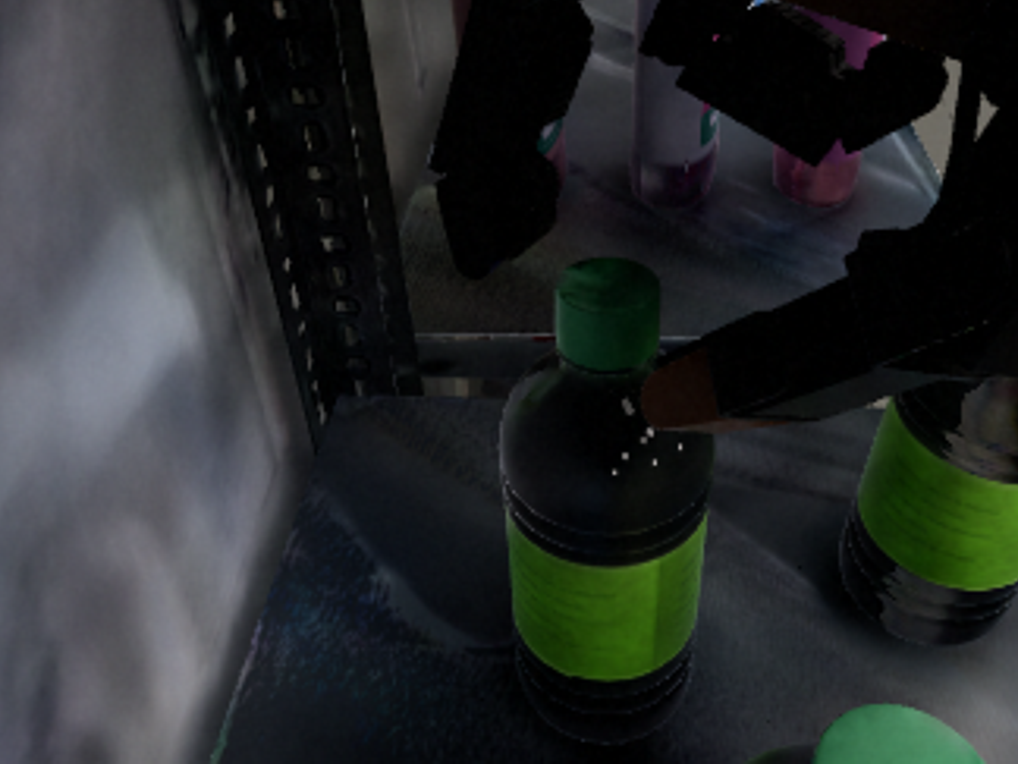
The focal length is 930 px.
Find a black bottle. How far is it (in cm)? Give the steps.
Position in the image: (582, 539)
Edges: (506, 501), (709, 501)
Size in pixels = 709 - 506 = 203 px
True size: about 6.4 cm
Depth = focal length * true size / size in pixels = 930 * 6.4 / 203 = 29.3 cm
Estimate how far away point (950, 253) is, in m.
0.166
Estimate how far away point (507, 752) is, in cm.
35.2
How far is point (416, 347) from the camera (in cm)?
54.3
